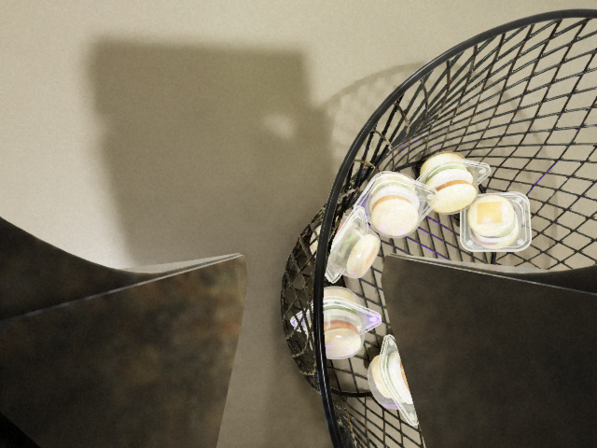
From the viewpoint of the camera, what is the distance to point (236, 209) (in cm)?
19.6

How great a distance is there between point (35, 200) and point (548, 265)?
11.84 inches

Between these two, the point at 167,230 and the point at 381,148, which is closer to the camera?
the point at 167,230

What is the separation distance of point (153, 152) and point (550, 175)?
25.5cm

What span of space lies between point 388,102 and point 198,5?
5.51 inches

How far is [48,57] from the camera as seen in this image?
17.3 cm

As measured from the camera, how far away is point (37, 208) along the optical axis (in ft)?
0.557

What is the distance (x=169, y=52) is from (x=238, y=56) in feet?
0.112

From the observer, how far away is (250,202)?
19.9cm

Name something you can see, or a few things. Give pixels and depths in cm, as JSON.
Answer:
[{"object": "black mesh basket", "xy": [333, 419], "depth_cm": 9.2}, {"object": "wrapped snack", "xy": [492, 219], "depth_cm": 20.9}]

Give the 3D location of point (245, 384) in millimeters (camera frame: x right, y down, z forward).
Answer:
(-27, 81, 194)

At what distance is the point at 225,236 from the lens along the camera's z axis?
194 mm

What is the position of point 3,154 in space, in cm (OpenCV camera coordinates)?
(-12.8, -3.0, 16.7)

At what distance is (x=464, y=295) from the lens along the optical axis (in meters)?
0.063

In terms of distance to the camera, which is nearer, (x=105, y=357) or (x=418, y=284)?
(x=105, y=357)

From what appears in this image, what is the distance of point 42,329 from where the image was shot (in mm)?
28

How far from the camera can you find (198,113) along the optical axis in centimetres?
19.3

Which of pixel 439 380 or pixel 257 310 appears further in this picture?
pixel 257 310
